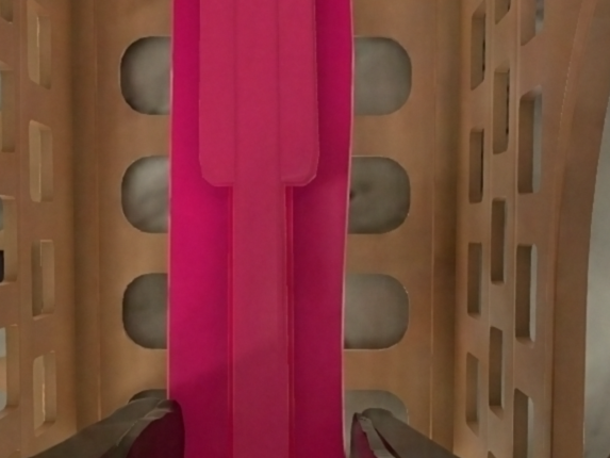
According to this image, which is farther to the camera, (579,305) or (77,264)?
(77,264)

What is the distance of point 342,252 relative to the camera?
135 millimetres

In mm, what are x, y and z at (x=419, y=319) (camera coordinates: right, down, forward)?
(24, 19, 193)

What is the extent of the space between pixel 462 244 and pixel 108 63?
3.16 inches

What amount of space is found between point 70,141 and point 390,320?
75mm

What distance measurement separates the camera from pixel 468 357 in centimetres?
17.7

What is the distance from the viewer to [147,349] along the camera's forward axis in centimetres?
19.3

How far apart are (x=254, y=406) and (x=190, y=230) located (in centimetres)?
2.9

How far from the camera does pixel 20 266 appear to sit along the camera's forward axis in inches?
6.12

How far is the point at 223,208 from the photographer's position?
0.135 metres

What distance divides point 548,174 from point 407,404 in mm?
87

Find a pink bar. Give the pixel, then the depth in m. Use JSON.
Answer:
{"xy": [267, 33], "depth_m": 0.132}

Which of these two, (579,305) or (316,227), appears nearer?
(579,305)

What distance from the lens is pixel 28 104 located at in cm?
16.2

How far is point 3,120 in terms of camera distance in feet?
0.506

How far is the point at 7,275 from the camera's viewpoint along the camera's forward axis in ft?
0.505

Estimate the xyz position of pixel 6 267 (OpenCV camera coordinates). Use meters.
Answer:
(-0.049, 0.006, 0.154)

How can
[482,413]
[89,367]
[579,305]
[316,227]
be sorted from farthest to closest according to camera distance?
[89,367] → [482,413] → [316,227] → [579,305]
